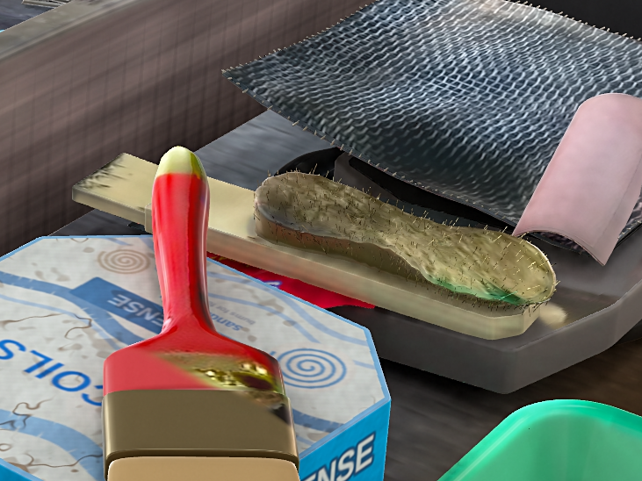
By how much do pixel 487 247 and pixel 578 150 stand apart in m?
0.082

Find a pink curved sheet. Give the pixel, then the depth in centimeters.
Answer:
(627, 139), 101.9 centimeters

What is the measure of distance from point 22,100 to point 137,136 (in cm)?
7.6

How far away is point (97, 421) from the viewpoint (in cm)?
84.1

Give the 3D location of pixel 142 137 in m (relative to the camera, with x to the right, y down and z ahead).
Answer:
(-0.062, -0.036, 1.086)

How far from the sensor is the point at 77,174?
41.67 inches

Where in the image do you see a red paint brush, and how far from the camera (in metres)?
(209, 397), 0.831 metres

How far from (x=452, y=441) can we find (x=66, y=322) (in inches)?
4.97

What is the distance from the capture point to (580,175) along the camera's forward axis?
3.267 ft

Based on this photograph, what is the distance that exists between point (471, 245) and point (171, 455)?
6.66 inches

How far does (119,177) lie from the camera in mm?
1006

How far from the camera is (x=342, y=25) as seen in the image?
1.102m

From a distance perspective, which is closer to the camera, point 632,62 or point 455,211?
point 455,211

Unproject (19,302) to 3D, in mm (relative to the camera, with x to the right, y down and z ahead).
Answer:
(-87, 18, 893)

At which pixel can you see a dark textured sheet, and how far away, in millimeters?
(508, 84), 1068 millimeters

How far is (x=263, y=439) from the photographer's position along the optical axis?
81.5 centimetres

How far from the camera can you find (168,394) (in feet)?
2.724

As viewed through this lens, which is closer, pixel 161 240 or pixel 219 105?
pixel 161 240

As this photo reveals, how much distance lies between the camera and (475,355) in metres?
0.937
